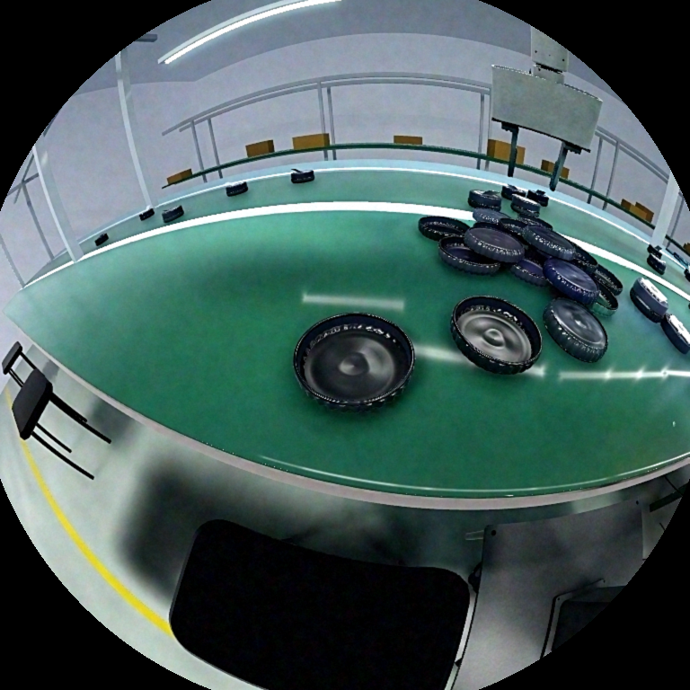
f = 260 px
camera to the dark round cover at column 576, row 336 distance pls
Give it in cm. No need to be exact. Just the number.
Answer:
11
If you stretched a string from the surface at column 165, row 381 straight to the round black cover at column 381, row 360, how long would it be, in cm? No need to be exact. Just the number.
Answer:
12
How far away from the viewer does the round black cover at column 381, row 360 sit, in cm? No need to be exact. Just the number.
Answer:
12
the surface at column 165, row 381 or the surface at column 433, row 444 nearer to camera
Answer:
surface at column 433, row 444
What's the additional depth of the surface at column 173, row 291 compared with the surface at column 103, row 384, in cm? No need to be exact. Just the number.
Answer:
7
Who is nearer to the camera, the surface at column 209, row 437 or the surface at column 571, row 314?
Answer:
surface at column 209, row 437
Distance of the surface at column 373, row 349 from camera < 6 centimetres?
Answer:
Nope
